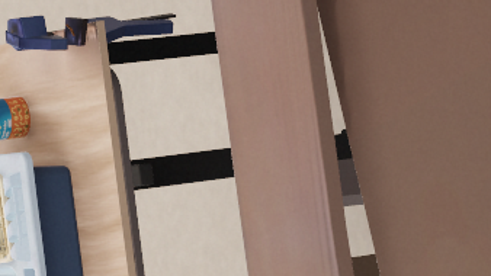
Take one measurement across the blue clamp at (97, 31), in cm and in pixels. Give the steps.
Actual size ≈ 25.2 cm
Opposite edges: (5, 34), (172, 30)
Size in the image = √((172 − 5)² + (34 − 30)²) = 167 px
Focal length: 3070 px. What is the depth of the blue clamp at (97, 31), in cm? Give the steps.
Depth = focal length × actual size / size in the image = 3070 × 25.2 / 167 = 463.3 cm
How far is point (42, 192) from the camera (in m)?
4.367
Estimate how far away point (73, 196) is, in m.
4.400
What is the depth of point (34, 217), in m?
4.350
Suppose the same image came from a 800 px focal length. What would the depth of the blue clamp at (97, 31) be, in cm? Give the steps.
Depth = focal length × actual size / size in the image = 800 × 25.2 / 167 = 120.7 cm
